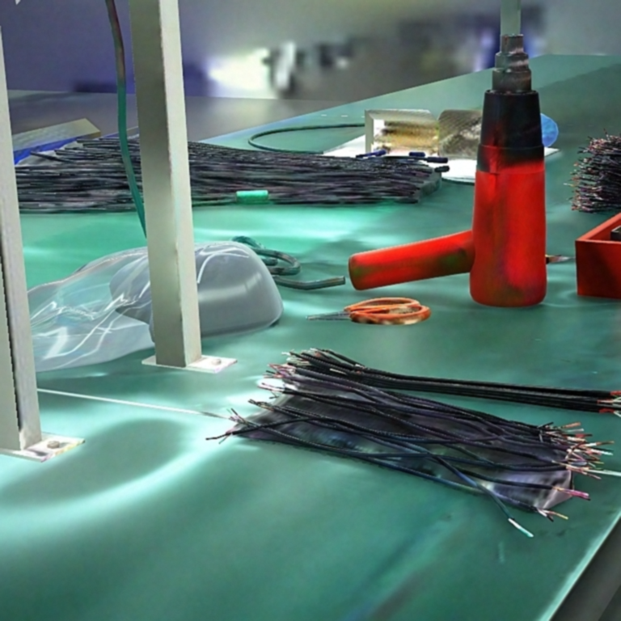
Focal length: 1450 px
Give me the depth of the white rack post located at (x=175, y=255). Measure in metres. ~1.13 metres.
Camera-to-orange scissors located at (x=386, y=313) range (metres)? ~1.30 metres.
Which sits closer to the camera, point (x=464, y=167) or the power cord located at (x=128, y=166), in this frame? The power cord located at (x=128, y=166).
